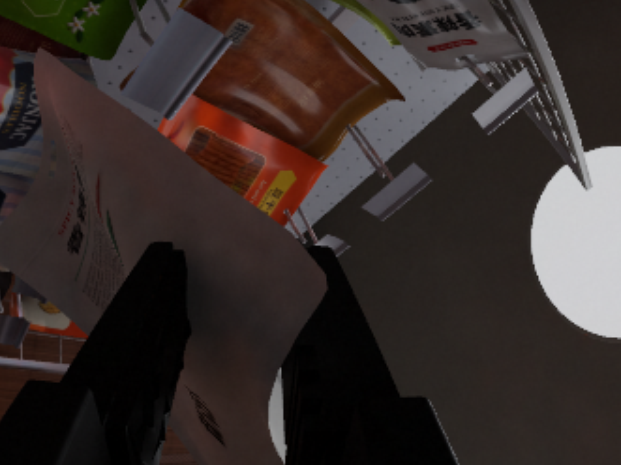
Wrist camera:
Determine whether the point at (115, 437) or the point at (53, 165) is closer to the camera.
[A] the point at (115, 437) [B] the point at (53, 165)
[A] the point at (115, 437)
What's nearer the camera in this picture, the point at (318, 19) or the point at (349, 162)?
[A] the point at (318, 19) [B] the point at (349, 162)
[A] the point at (318, 19)
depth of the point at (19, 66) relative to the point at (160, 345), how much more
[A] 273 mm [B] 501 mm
[A] 273 mm
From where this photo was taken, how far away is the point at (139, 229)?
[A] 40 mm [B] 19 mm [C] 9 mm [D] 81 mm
[D] 81 mm
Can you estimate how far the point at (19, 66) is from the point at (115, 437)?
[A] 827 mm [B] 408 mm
[B] 408 mm
